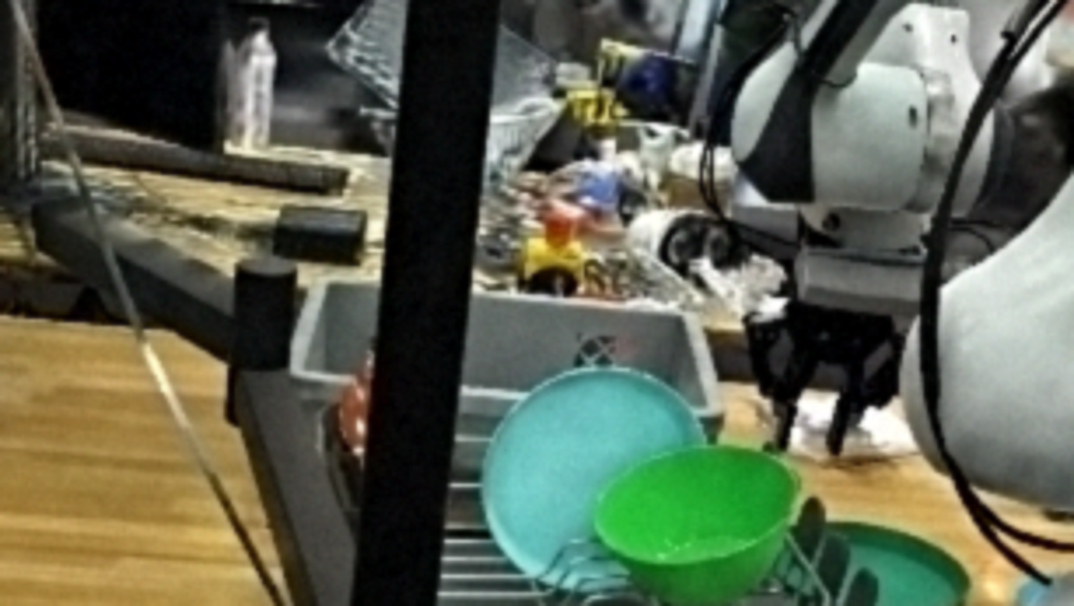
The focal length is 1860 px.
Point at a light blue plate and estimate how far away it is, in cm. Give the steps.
Location: (554, 499)
Edges: (486, 525), (661, 382)
Apparent size = sqrt((661 - 486)^2 + (525 - 382)^2) = 226 px
Physical size: about 17.6 cm
Depth = focal length * physical size / apparent size = 1860 * 17.6 / 226 = 144.8 cm
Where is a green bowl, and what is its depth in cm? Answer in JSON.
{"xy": [722, 541], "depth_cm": 147.8}
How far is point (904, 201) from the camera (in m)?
1.20
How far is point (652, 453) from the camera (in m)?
1.50
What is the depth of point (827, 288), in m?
1.25
